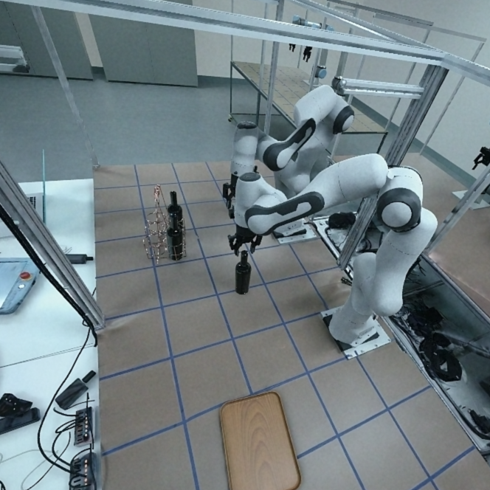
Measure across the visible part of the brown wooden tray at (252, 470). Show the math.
Physical size: about 22.0 cm
Opposite edges: (225, 458), (292, 442)
Size in pixels = sqrt((292 - 225)^2 + (458 - 442)^2) = 69 px
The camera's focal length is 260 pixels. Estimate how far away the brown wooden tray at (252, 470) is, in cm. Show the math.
Distance from the camera = focal length * physical size / size in pixels = 260 * 22.0 / 69 = 82.9 cm
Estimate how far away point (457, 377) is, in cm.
189.3
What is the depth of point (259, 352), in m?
1.08
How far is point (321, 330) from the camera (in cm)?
119.7
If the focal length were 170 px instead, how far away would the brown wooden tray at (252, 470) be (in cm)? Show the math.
Distance from the camera = focal length * physical size / size in pixels = 170 * 22.0 / 69 = 54.2 cm
